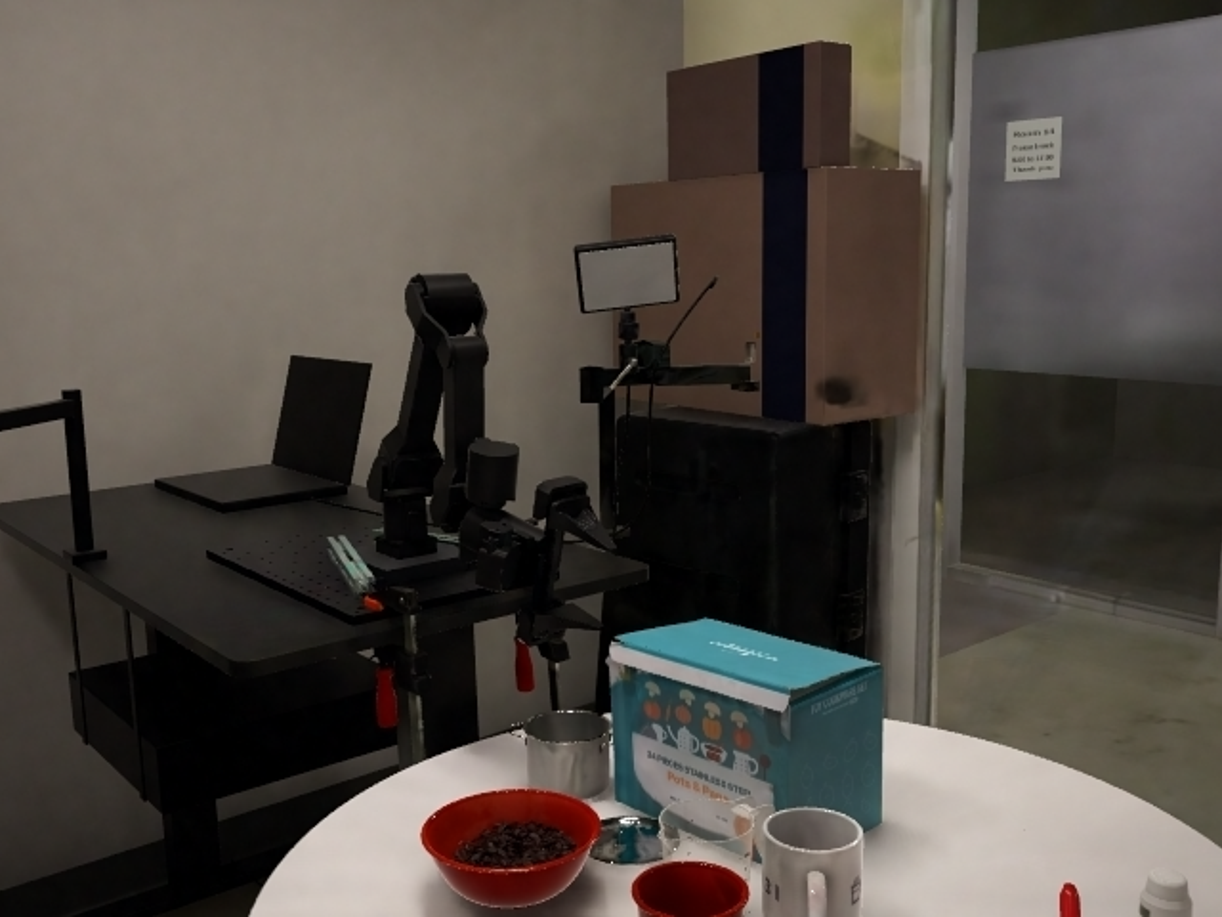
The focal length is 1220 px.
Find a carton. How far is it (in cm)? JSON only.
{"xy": [789, 104], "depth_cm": 255.0}
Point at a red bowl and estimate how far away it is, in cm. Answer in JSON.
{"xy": [583, 822], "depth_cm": 114.0}
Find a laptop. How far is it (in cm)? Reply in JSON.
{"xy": [327, 392], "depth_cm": 236.0}
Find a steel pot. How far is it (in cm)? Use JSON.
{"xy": [556, 767], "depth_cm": 127.7}
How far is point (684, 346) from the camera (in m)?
2.916
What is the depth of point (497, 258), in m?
2.944
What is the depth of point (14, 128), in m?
2.232
